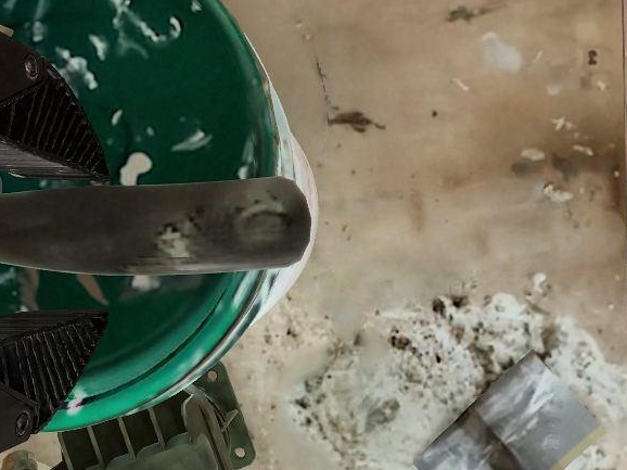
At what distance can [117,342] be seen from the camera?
0.645 feet

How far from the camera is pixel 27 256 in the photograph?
16.9 cm

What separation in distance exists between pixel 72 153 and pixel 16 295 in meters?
0.070

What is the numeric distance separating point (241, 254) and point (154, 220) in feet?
0.086

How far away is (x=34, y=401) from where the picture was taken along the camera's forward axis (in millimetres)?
143

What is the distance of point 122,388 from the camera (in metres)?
0.193

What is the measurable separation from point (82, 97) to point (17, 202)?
50 mm

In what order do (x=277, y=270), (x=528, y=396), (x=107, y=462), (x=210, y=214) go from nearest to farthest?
(x=210, y=214)
(x=277, y=270)
(x=107, y=462)
(x=528, y=396)

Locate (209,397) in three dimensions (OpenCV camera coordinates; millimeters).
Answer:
(-68, 108, 375)

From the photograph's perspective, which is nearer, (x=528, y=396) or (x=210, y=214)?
(x=210, y=214)

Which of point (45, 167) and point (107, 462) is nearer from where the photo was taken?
point (45, 167)

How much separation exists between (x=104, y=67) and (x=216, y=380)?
0.856 feet

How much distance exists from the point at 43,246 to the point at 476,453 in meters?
0.337

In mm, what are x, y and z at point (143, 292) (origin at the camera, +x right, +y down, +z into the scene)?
(-59, 20, 196)

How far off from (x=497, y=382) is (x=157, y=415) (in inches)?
9.26

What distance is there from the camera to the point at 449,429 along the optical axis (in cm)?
40.1

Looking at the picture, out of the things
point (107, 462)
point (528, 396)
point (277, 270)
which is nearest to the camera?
point (277, 270)

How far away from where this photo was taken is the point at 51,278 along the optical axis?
0.653ft

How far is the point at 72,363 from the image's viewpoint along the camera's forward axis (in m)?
0.160

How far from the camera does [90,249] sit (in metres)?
0.164

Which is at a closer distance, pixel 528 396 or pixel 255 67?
pixel 255 67

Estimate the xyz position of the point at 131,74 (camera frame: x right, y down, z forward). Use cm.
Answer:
(-6.4, -5.6, 19.9)

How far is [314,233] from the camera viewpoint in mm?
400
